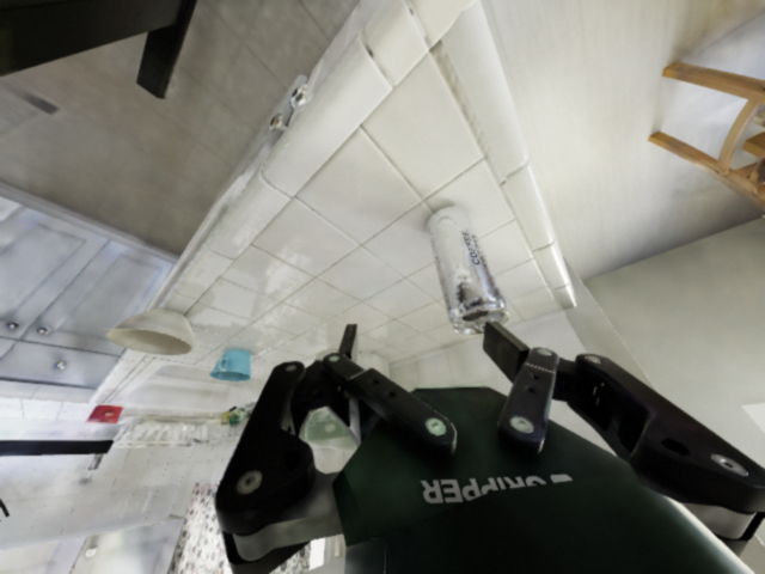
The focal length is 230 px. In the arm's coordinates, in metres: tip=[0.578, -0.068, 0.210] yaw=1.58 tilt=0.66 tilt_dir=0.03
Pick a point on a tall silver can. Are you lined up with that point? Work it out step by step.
Tall silver can: at (463, 286)
Spot straight below the gripper: (396, 186)
Gap right in the image ≈ 0.056 m
Gap up in the image ≈ -0.031 m
Image right, in the arm's axes = (cos(yaw), sin(yaw)) = (cos(1.58), sin(1.58)) = (-0.009, 1.000)
Image up, in the arm's axes = (-sin(yaw), cos(yaw)) = (-1.000, -0.009)
Move = gap right × image right + gap up × image up = 0.056 × (-0.009, 1.000) + (-0.031) × (-1.000, -0.009) = (0.030, 0.056) m
Goal = tip + move = (0.578, -0.068) + (0.030, 0.056) = (0.608, -0.012) m
Distance to move = √(0.030² + 0.056²) = 0.064 m
Lined up (within 0.02 m)? 0.064 ≥ 0.02, so no
